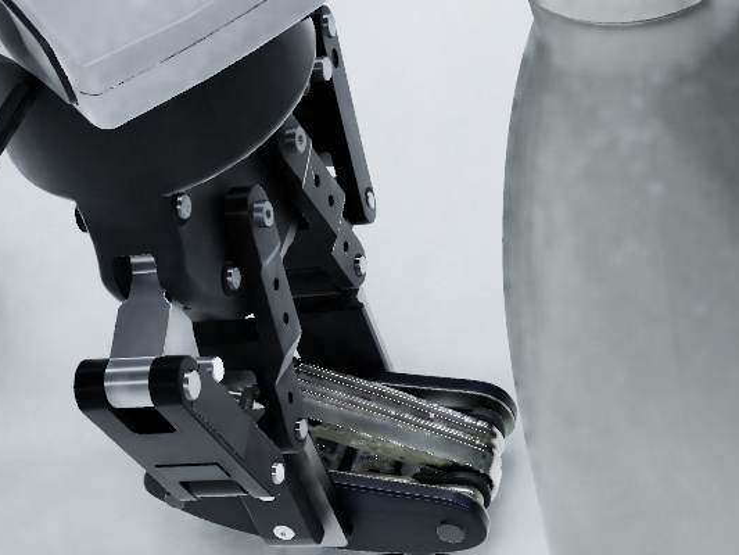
What's the depth of the point at (93, 219) in this frame?
1. 11.0 inches
2. 2.3 inches
3. 5.1 inches
4. 24.1 inches
4
What's the z-distance of the point at (235, 509) from the camera?
1. 57.7 inches
2. 27.6 inches
2
If you stretched a string from the point at (208, 196) straight to the point at (4, 21), how long would it be?
1. 7.9 inches
2. 3.6 inches
2
What's the depth of the point at (147, 350) in this frame?
1. 40.2 inches
2. 24.0 inches
2
how far is it the point at (235, 509) to the point at (93, 219)
1. 1.9 inches
2. 4.6 inches
3. 2.9 inches
4. 7.1 inches
2
Who's farther from the camera here, the point at (357, 143) or the point at (4, 21)?
1. the point at (357, 143)
2. the point at (4, 21)
1
In this picture, how far from the camera is the point at (208, 196)?
1. 11.3 inches
2. 24.7 inches
2
